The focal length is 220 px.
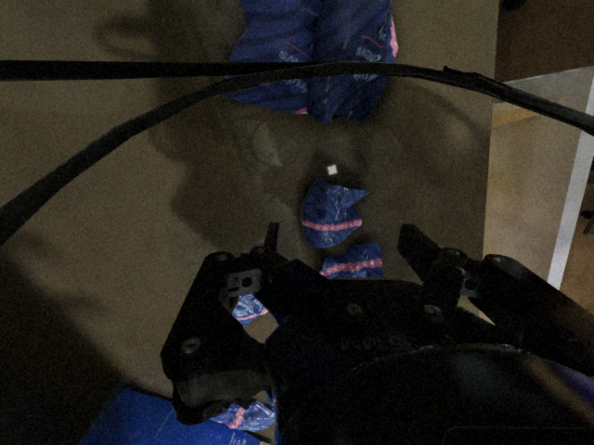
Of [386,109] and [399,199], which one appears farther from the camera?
[399,199]

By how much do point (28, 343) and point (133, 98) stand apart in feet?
1.10

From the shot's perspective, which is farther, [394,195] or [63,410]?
[63,410]

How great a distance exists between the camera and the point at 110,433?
0.26 m

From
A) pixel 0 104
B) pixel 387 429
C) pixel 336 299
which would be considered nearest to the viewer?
pixel 387 429

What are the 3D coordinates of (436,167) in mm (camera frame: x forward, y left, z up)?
(191, -120, 47)

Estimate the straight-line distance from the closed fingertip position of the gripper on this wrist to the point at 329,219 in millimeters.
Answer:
13

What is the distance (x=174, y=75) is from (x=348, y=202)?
0.14 meters

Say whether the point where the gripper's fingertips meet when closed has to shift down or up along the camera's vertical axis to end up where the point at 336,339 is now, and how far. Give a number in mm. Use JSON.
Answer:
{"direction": "down", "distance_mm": 32}

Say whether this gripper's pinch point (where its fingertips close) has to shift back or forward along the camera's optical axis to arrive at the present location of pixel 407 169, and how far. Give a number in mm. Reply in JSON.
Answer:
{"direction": "forward", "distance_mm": 19}

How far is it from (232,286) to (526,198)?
390mm

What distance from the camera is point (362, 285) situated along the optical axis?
0.310 ft

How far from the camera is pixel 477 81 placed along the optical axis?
0.08 m

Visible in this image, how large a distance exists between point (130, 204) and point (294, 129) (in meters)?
0.16

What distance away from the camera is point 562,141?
239mm

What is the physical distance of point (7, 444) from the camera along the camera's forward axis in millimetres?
289

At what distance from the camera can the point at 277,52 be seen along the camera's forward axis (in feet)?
0.46

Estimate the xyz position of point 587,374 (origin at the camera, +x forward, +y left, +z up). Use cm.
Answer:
(6.6, -8.6, -4.5)

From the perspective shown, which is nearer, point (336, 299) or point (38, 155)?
point (336, 299)

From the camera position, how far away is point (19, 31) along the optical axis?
0.15m

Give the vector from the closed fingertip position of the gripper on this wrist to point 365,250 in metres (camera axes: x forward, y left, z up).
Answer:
(0.037, -0.034, -0.022)

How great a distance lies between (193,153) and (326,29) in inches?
5.10

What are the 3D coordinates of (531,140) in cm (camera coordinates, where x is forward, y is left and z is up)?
(27.1, -28.5, 10.0)

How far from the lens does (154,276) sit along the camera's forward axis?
9.24 inches

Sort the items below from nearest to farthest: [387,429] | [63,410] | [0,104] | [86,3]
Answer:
[387,429] → [86,3] → [0,104] → [63,410]

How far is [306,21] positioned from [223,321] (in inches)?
6.72

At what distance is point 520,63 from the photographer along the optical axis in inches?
36.45
